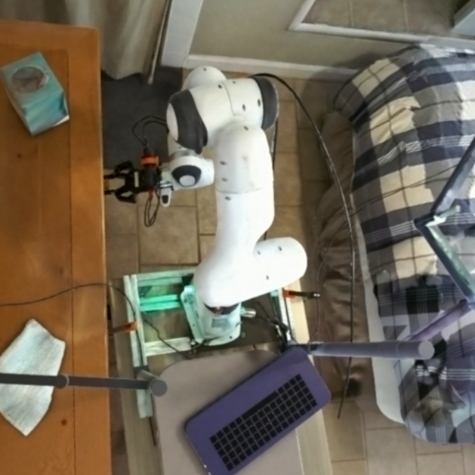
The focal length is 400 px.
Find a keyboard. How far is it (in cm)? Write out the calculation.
Position in the image: (299, 395)
Edge pixels: (198, 455), (317, 372)
Apparent size = sqrt((317 - 198)^2 + (455 - 372)^2) = 145 px
Actual size ≈ 37.2 cm
Distance from the camera = focal length * actual size / apparent size = 400 * 37.2 / 145 = 102.6 cm
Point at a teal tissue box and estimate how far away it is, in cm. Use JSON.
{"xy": [43, 100], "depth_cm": 95.9}
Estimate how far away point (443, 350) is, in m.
1.507
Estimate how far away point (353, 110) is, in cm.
187.5
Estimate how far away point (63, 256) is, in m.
1.036
